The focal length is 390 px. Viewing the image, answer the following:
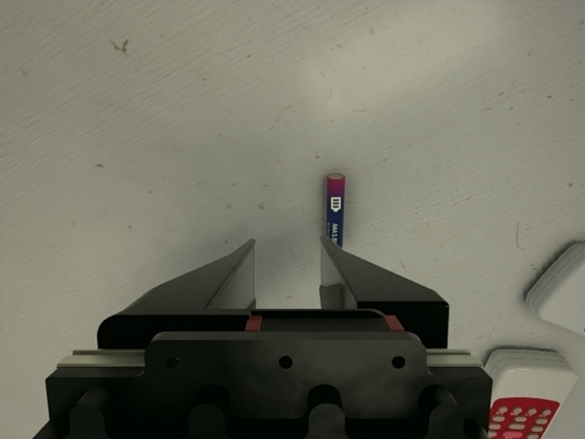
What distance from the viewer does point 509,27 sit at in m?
0.174

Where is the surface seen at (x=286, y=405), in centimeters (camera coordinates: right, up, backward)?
(-0.1, -3.3, -7.0)

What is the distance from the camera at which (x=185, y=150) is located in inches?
8.02

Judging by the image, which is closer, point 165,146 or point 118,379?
point 118,379

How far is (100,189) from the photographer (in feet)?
0.705

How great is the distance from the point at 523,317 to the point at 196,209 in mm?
219

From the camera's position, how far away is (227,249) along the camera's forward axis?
232 mm

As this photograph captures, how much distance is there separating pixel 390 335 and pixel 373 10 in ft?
0.507

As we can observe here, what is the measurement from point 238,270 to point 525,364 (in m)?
0.227

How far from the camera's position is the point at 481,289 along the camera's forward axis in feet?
0.794

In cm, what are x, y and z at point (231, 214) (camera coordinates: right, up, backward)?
(-3.5, 0.3, -22.1)

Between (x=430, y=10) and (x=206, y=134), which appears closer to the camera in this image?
(x=430, y=10)

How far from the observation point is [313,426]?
6.4cm

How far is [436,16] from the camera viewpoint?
0.567 ft

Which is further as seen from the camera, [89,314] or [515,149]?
[89,314]

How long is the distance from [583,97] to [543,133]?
2.3 cm

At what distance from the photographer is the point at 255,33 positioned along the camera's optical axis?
177 mm

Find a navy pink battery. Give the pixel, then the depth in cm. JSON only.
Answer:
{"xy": [334, 228], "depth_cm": 21.2}
